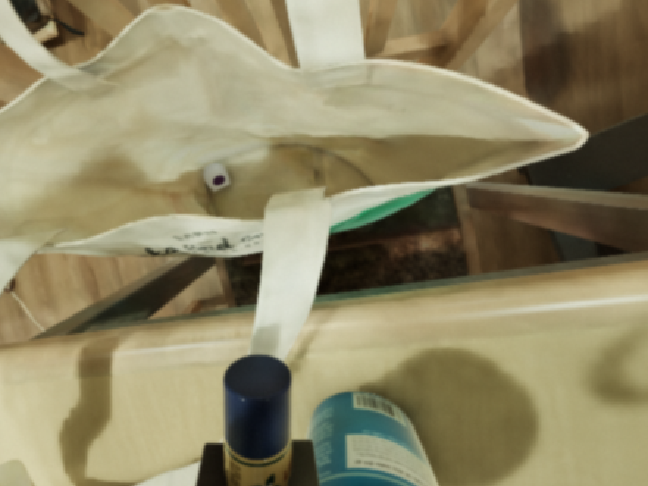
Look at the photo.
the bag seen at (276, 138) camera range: 46 cm
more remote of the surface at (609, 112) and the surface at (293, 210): the surface at (609, 112)
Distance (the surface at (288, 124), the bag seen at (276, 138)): 10 cm
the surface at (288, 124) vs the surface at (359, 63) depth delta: 22 cm
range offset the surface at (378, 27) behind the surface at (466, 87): 17 cm
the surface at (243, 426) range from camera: 7 cm
